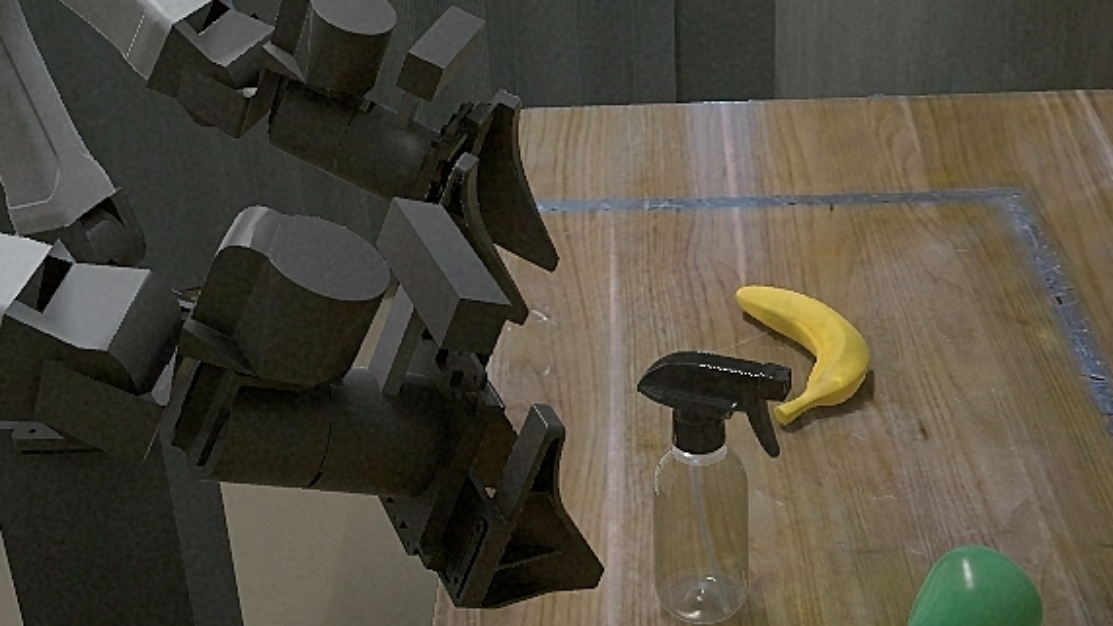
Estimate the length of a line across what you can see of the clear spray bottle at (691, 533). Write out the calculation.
Real size ~ 5.8 cm
Opposite edges: (652, 533), (749, 533)
Size in pixels = 749 - 652 = 97 px
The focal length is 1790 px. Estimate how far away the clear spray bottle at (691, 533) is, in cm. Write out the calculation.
Distance = focal length * real size / size in pixels = 1790 * 5.8 / 97 = 107.0 cm
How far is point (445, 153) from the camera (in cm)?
113.2
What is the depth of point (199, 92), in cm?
117.6
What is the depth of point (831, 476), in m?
1.226
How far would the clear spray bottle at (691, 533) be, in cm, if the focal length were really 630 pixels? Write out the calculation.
Distance = focal length * real size / size in pixels = 630 * 5.8 / 97 = 37.7 cm
